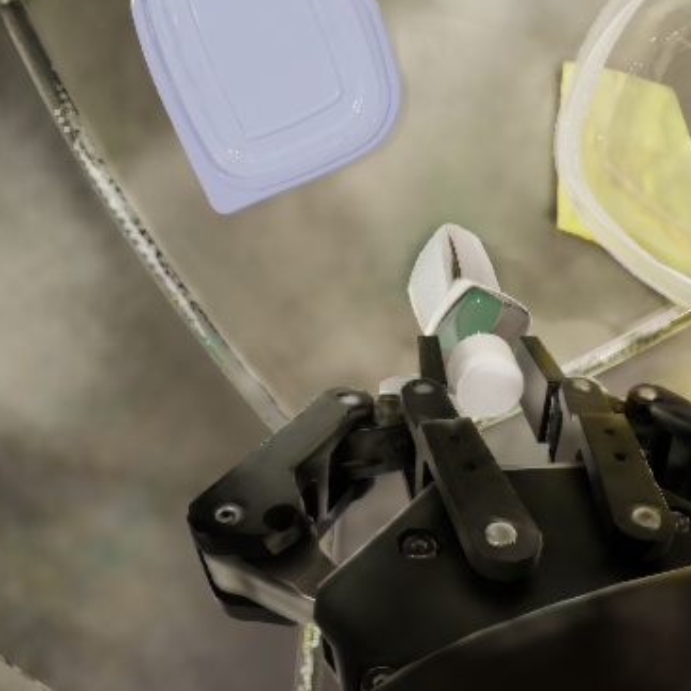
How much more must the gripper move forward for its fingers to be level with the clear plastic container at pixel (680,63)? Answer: 3.4 in
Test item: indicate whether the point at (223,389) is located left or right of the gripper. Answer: Left
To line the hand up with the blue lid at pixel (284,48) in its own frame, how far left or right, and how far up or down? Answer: 3.2 in to the left and 5.1 in up
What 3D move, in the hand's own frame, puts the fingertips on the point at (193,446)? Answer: 5.2 in to the left, 2.5 in down and 1.5 in forward
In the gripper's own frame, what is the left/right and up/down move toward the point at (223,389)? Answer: 5.1 in to the left and 2.3 in down
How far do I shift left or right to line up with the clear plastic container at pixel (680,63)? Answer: 5.1 in to the right
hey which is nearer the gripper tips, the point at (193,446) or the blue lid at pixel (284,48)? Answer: The point at (193,446)
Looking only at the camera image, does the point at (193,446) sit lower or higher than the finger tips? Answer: Lower
